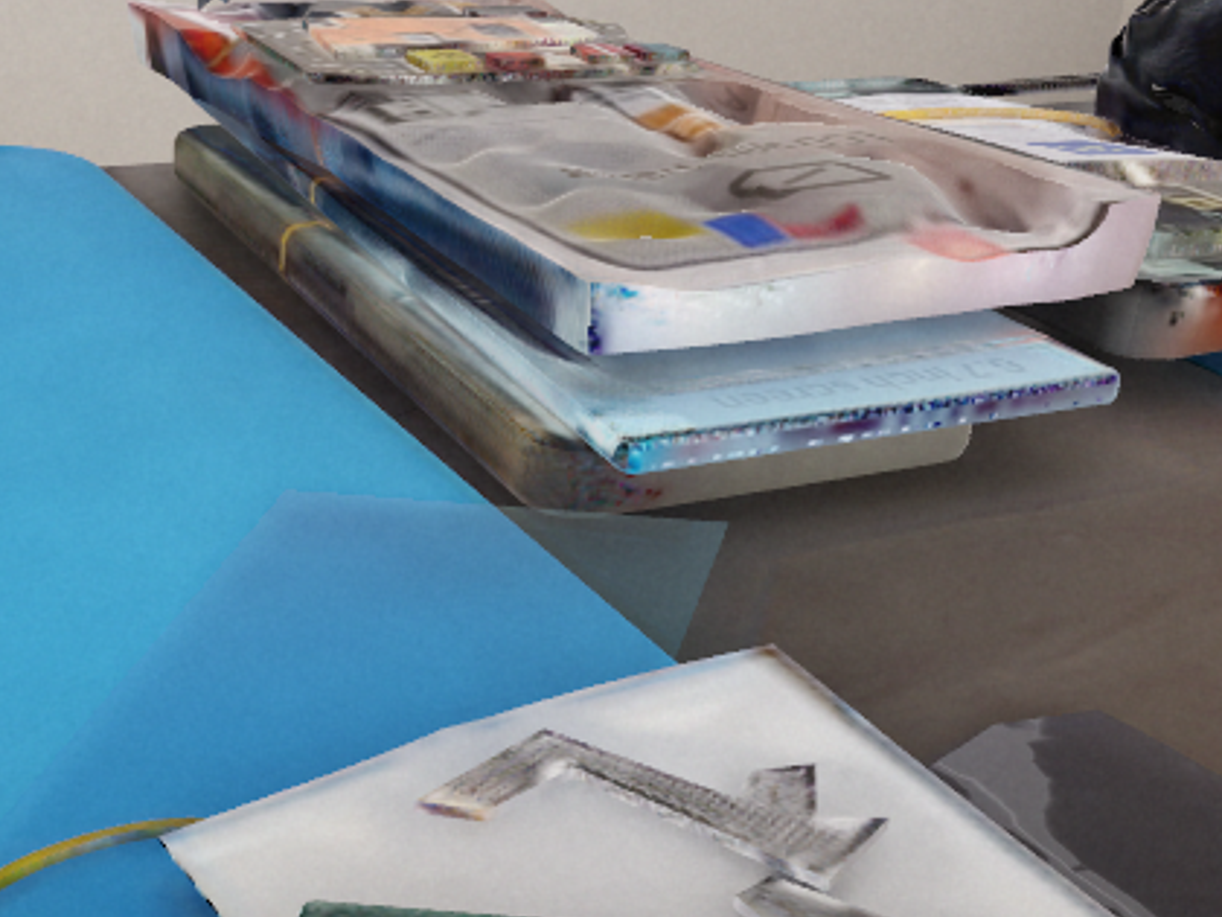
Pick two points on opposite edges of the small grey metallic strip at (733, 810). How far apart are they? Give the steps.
Real span ≈ 3.4 cm
Edges: (480, 762), (878, 838)
Apparent span = √((878 − 480)² + (838 − 762)²) = 405 px
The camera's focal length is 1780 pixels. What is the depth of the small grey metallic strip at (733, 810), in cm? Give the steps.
Distance from the camera = focal length × real span ÷ apparent span = 1780 × 3.4 ÷ 405 = 14.9 cm
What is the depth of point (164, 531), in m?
0.21
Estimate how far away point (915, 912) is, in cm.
14.2
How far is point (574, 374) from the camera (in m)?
0.22
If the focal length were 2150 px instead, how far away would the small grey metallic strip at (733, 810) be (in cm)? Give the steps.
Distance from the camera = focal length × real span ÷ apparent span = 2150 × 3.4 ÷ 405 = 18.0 cm
